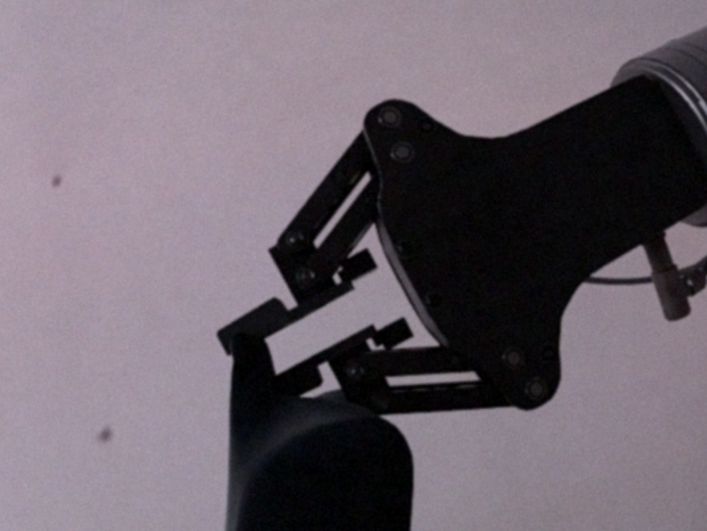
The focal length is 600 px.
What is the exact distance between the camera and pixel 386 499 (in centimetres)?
9.9

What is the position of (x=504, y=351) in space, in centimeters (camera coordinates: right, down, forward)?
(3.9, 2.1, 15.2)

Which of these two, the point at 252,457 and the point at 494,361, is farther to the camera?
the point at 494,361

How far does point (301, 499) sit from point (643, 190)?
125 millimetres

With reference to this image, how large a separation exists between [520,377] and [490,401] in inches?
0.42

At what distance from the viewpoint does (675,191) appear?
0.516ft

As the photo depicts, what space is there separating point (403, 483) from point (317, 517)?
1.7 cm

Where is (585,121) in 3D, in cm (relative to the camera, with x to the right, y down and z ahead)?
(6.5, -4.1, 15.9)

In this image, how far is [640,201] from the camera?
0.16 meters

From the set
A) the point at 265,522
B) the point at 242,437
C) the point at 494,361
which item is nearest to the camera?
the point at 265,522

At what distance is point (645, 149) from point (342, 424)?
11.9 centimetres

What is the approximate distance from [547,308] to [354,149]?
66 millimetres

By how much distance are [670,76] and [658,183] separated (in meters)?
0.03

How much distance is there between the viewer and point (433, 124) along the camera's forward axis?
0.517 ft

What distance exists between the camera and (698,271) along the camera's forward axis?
0.17m

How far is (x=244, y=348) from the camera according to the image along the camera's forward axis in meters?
0.15

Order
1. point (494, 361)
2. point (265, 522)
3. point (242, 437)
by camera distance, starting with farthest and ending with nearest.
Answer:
point (494, 361), point (242, 437), point (265, 522)

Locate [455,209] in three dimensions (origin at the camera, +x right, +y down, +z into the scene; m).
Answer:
(0.027, -0.015, 0.156)

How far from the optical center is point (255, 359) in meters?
0.15

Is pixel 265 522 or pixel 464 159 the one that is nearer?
pixel 265 522

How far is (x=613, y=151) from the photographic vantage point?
0.16 m

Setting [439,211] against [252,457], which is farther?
[439,211]

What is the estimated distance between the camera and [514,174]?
0.16 metres
